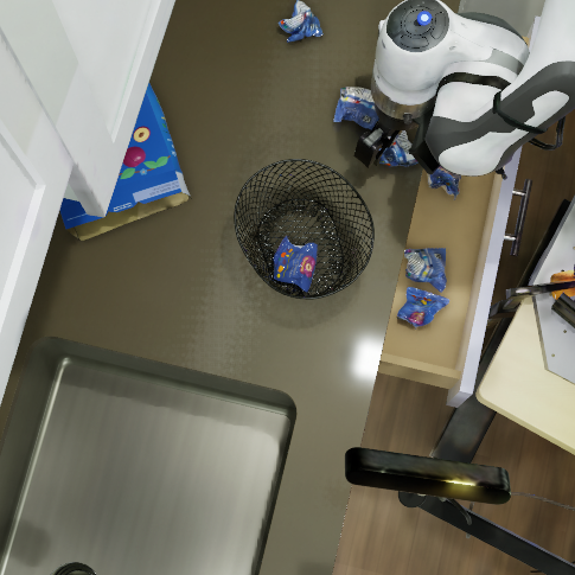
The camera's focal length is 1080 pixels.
Q1. distance from camera to pixel (216, 255)? Roughly is fine. Say it as you would aloud.
A1. one hundred fifty-four centimetres

Q2. Depth of the crumpled sachet @ (300, 16) from the viewer? Roughly is fine. Say it as you would aloud.
A2. one hundred fifty-nine centimetres

Q3. What is the distance between the camera and the black basket @ (262, 237)? Roughly is fine. Say it as you would aloud.
A3. one hundred fifty-four centimetres

Q4. From the camera, how far is the blue sachet @ (420, 307)? Roughly is fine. Say it as you would aloud.
A4. one hundred sixty-six centimetres

Q5. How much distance lies between the blue sachet @ (420, 307) and the black basket @ (262, 237), point to point? Roughly is fine. Say it as you would aloud.
A5. twenty-nine centimetres

Q6. i need the depth for pixel (547, 241)
Roughly is fine. Say it as you would aloud.
A6. two hundred forty-two centimetres

